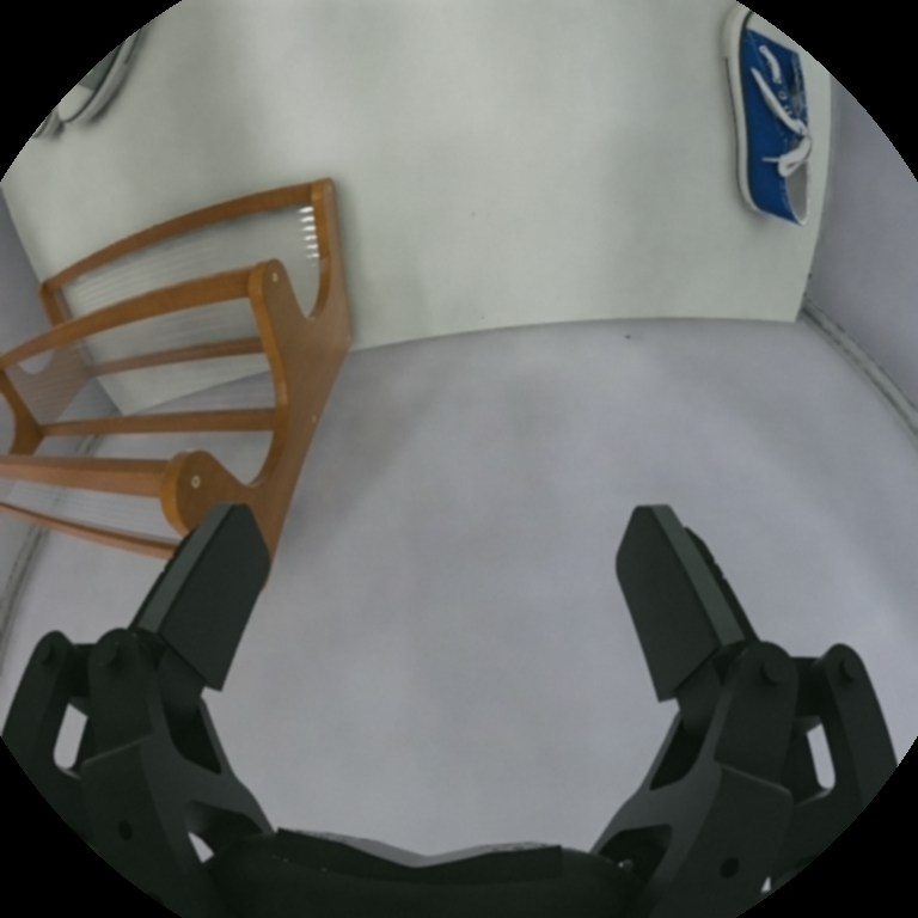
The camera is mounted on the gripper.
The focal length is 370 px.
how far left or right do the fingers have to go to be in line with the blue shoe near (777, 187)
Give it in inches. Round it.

right by 12

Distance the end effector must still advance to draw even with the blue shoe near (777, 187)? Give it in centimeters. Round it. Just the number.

23

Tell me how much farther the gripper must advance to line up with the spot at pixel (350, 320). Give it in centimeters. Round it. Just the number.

34

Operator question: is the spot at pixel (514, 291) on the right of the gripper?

Yes

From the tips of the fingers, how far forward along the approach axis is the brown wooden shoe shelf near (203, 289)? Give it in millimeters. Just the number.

161

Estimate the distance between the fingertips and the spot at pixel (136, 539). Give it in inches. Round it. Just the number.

10

